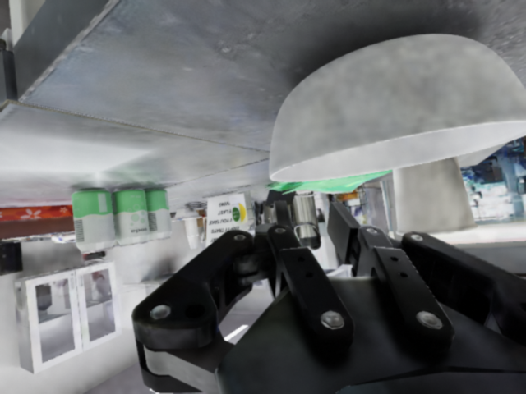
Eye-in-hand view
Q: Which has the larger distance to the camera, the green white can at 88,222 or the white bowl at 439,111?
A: The green white can.
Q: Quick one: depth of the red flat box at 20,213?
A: 64.3 cm.
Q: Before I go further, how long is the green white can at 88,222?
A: 12.1 cm.
